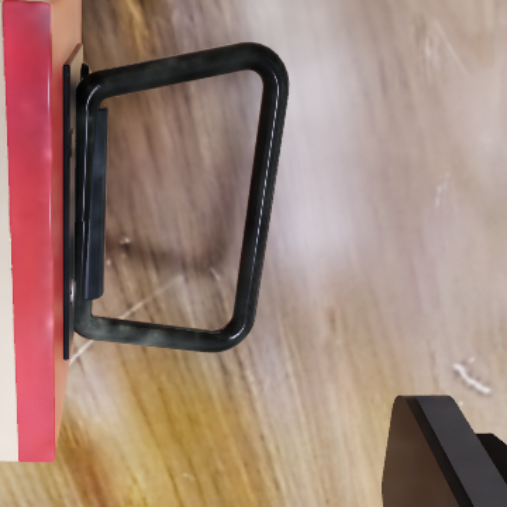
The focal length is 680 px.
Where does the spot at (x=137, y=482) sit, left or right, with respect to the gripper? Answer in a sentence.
Relative to my fingers, the spot at (x=137, y=482) is on my left.

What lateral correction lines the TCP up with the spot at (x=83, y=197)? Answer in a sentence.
The lateral offset of the spot at (x=83, y=197) from the gripper fingertips is 2.7 cm to the left.

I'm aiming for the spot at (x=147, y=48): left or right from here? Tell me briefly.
The spot at (x=147, y=48) is positioned to the gripper's left.

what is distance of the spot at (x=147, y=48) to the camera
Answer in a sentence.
The estimated depth of the spot at (x=147, y=48) from the camera is 22.7 cm.

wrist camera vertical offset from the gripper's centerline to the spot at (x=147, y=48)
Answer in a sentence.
The vertical component of the spot at (x=147, y=48)'s offset from the gripper axis, in the wrist image, is 3.8 cm up.

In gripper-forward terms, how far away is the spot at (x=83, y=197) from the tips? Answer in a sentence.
To be level with the spot at (x=83, y=197), the gripper must still advance 10.2 cm.

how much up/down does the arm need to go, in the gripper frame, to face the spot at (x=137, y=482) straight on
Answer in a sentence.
In the eye-in-hand camera, the up/down gap between the gripper's aim and the spot at (x=137, y=482) is 14.7 cm down.

